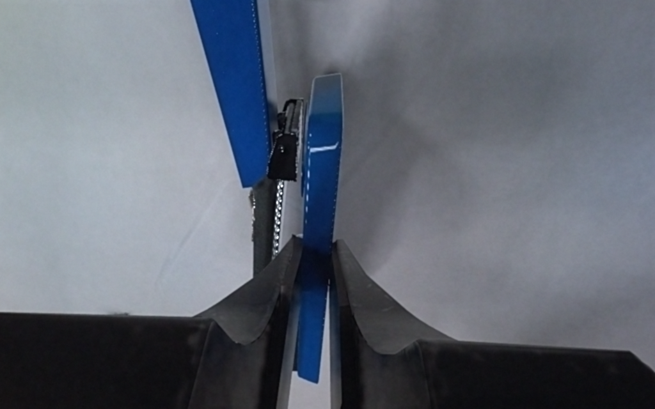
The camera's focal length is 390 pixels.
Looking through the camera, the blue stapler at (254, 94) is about 0.11m away.
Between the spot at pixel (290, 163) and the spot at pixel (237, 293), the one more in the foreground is the spot at pixel (237, 293).
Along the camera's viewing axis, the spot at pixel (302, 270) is 0.14m out.
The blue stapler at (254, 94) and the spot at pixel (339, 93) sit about 0.03m from each other.
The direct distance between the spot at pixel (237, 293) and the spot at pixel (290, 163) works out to 0.05m.
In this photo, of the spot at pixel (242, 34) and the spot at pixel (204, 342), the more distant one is the spot at pixel (242, 34).
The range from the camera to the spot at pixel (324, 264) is 0.13m.
